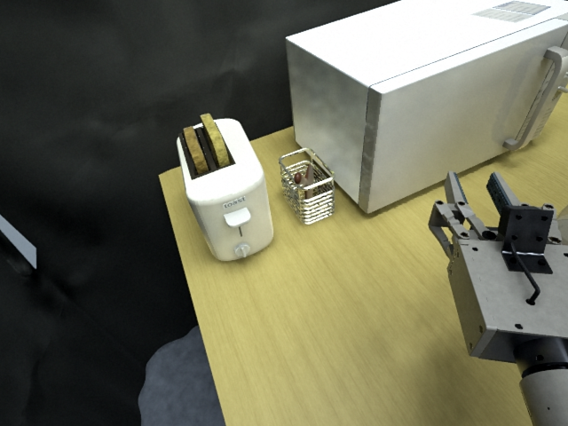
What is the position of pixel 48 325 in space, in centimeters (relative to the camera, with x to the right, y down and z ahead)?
(-56.6, 26.9, 73.8)

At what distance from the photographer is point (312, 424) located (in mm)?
398

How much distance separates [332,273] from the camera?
54.2 cm

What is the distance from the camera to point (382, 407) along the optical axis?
1.330 ft

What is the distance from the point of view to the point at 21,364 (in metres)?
0.636

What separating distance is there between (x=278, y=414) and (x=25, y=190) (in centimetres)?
64.6

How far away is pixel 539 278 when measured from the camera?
0.243 meters

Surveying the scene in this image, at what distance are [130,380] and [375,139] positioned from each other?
3.626ft

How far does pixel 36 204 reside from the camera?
661 mm

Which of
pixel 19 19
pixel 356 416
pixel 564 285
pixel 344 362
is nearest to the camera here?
pixel 564 285

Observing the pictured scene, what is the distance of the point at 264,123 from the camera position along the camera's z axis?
834 millimetres

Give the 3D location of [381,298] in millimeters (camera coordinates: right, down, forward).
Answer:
(147, 131, 504)

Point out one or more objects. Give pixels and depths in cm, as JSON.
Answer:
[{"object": "toast slice", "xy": [221, 155], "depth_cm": 50.2}, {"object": "wire utensil holder", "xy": [287, 187], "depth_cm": 61.9}]

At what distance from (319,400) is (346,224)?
300 millimetres

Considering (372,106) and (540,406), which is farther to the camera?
(372,106)

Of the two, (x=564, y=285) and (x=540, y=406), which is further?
(x=564, y=285)

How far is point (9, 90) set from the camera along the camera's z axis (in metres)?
0.544

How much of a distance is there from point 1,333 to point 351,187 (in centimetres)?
74.3
